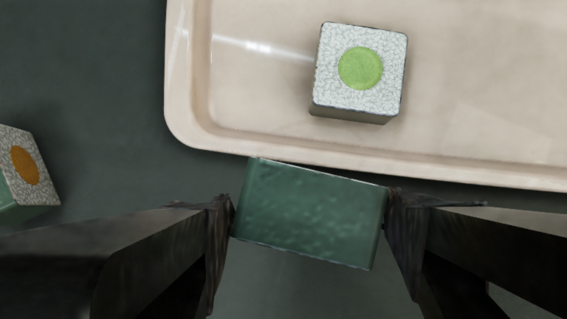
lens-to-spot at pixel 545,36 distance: 0.22m
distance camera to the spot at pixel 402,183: 0.21m
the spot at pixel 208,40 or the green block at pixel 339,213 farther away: the spot at pixel 208,40
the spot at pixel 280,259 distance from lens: 0.21m
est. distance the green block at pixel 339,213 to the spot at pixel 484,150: 0.13m
